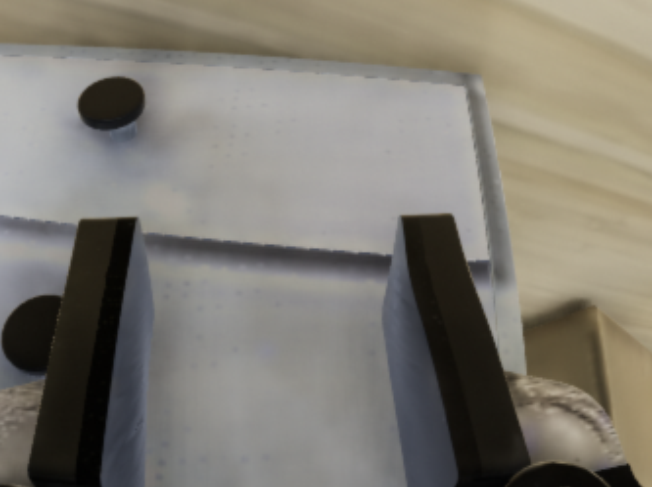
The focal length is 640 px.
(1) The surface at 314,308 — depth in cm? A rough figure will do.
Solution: About 11 cm
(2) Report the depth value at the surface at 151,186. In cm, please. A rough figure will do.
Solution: About 13 cm
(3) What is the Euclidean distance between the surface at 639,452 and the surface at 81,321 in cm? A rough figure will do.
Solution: About 23 cm
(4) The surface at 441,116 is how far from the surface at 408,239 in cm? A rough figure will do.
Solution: About 7 cm
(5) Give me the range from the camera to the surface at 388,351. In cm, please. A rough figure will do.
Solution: About 9 cm
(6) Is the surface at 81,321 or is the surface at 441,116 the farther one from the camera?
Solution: The surface at 441,116
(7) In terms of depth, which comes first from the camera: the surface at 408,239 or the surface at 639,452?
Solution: The surface at 408,239
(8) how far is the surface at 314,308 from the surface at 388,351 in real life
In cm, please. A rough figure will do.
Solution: About 3 cm
